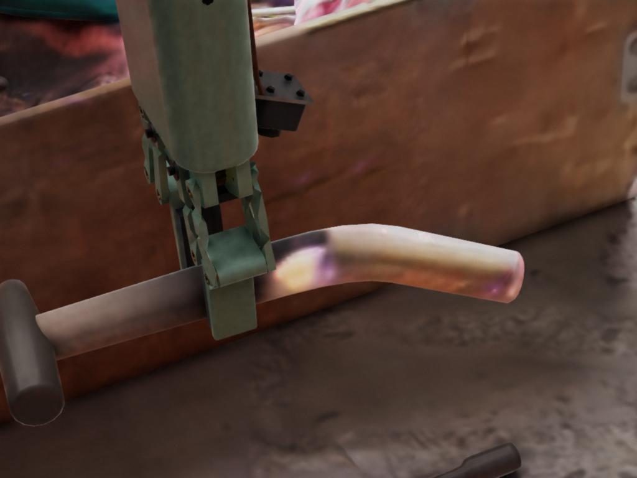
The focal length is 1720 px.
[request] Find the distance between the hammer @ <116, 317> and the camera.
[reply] 33.3 inches
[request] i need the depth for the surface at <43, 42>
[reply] 46.3 inches
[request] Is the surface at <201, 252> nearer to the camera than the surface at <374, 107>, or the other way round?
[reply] The surface at <201, 252>
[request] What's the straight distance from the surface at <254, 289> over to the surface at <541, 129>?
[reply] 13.1 inches
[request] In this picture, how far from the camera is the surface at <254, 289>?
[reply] 33.3 inches
